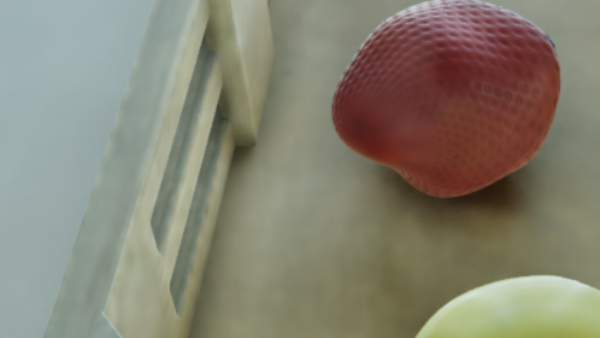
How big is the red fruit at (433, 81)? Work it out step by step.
Real span ≈ 4.4 cm
Opposite edges: (364, 41), (542, 145)
Span in the image = √((542 − 364)² + (145 − 41)²) = 206 px
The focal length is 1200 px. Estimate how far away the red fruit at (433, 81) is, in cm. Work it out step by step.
Distance = focal length × real span / span in the image = 1200 × 4.4 / 206 = 25.6 cm
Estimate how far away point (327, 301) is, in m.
0.256
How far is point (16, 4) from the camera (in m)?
0.329
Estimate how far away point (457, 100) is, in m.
0.241
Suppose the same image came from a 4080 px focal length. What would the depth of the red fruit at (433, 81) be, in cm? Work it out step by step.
Distance = focal length × real span / span in the image = 4080 × 4.4 / 206 = 87.1 cm
